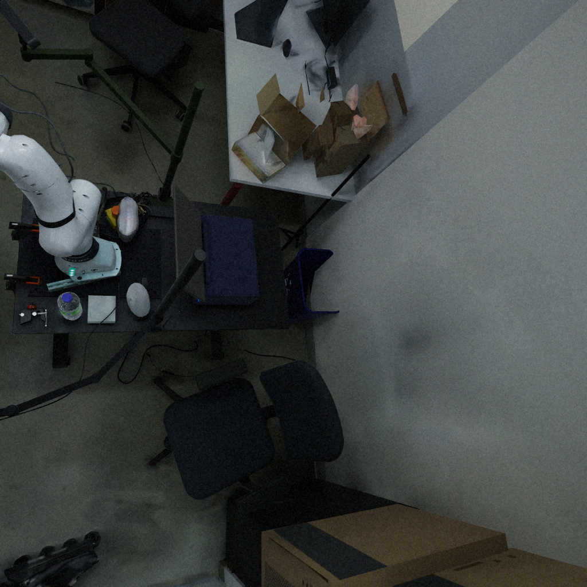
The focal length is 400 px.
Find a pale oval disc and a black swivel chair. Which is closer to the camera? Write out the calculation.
Pale oval disc: at (139, 302), depth ≈ 148.8 cm
Black swivel chair: at (222, 415), depth ≈ 195.8 cm
Comparison: 148.8 < 195.8
Closer to the camera: pale oval disc
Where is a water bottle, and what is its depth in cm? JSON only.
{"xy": [66, 300], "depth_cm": 131.7}
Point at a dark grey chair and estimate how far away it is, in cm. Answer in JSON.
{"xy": [155, 36], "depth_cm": 243.3}
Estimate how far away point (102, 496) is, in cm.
205.2
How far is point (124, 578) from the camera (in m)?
2.00
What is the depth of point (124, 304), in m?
1.58
